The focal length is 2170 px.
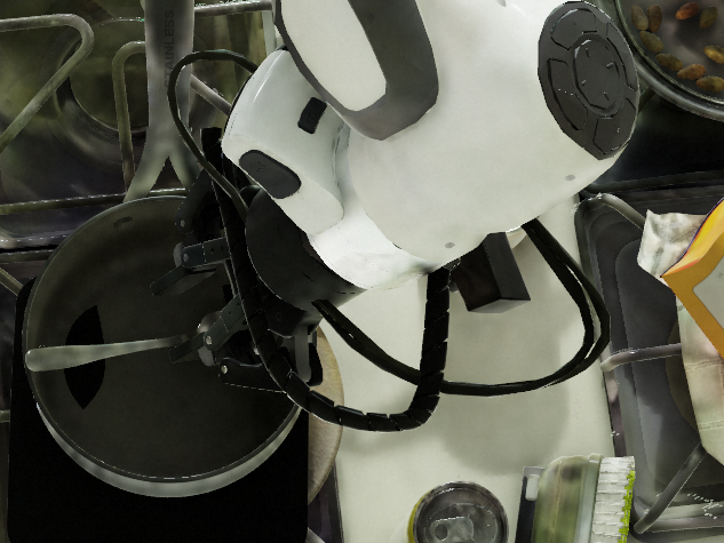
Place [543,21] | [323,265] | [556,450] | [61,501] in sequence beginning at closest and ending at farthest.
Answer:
[543,21]
[323,265]
[61,501]
[556,450]

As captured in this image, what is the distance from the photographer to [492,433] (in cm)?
135.5

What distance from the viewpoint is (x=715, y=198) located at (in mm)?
1404

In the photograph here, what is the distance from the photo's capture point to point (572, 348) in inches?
54.03

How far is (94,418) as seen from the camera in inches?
50.40

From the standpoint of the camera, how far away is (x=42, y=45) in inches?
55.68

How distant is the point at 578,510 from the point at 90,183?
37.4cm

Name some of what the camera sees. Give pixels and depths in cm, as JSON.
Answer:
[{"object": "utensil", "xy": [39, 359], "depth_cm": 120.1}]

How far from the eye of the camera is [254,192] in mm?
1138

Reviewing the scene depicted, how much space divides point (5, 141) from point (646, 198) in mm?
408

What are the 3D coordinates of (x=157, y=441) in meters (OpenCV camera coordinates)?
(-0.121, 0.101, 1.280)

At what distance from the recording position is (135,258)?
130.3 cm

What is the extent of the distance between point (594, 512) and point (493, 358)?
0.121 meters

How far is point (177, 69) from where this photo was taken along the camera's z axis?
3.628 feet

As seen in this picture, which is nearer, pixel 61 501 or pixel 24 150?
pixel 61 501

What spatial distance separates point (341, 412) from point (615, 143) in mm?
216

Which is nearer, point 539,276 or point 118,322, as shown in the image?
point 118,322

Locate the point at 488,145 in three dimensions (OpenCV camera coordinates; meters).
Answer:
(0.056, -0.056, 0.961)
